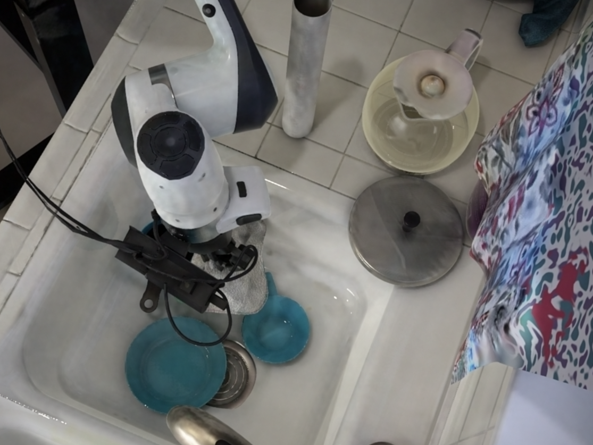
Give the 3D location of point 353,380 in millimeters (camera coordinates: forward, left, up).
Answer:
(1093, -75, -209)

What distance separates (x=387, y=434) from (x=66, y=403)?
0.410 m

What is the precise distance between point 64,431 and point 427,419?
452 millimetres

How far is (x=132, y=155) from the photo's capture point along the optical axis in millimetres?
897

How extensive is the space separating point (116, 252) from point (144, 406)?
0.764 ft

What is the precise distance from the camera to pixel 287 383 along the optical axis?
123.1 cm

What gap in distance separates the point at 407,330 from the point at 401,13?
0.487 metres

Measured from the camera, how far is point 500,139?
0.741 m

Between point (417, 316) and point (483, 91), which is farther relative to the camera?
point (483, 91)

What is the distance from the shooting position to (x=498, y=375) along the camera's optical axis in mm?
855

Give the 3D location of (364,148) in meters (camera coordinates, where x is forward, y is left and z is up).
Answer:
(1.165, -0.096, 0.105)

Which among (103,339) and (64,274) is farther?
(103,339)

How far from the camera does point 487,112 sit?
1.198m

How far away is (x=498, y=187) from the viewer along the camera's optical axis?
0.742 meters

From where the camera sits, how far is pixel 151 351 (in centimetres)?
123.0

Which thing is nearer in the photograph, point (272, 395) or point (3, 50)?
point (272, 395)

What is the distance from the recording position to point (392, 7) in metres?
1.251
